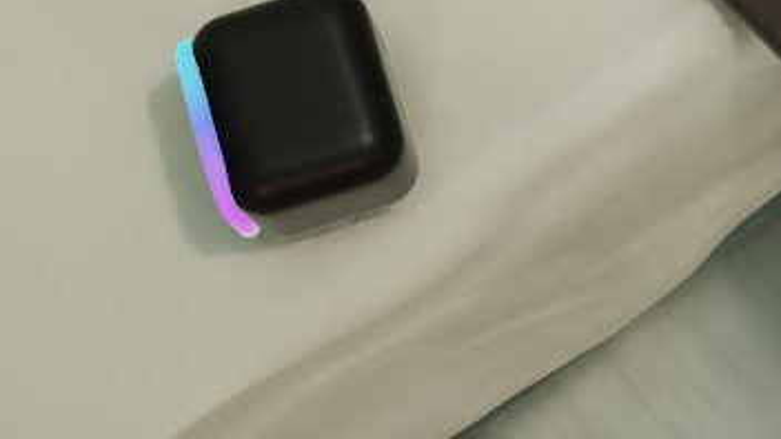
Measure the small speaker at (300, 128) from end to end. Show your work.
Actual size ≈ 9.2 cm
Opposite edges: (262, 2), (330, 223)
Size in the image = √((330 − 262)² + (223 − 2)²) = 231 px
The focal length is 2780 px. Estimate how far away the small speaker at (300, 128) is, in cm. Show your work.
Depth = focal length × actual size ÷ size in the image = 2780 × 9.2 ÷ 231 = 110.7 cm
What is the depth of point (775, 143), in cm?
126.8
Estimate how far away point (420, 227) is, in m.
1.100
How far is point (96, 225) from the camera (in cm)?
110.0
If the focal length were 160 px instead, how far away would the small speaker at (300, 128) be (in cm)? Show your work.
Depth = focal length × actual size ÷ size in the image = 160 × 9.2 ÷ 231 = 6.4 cm
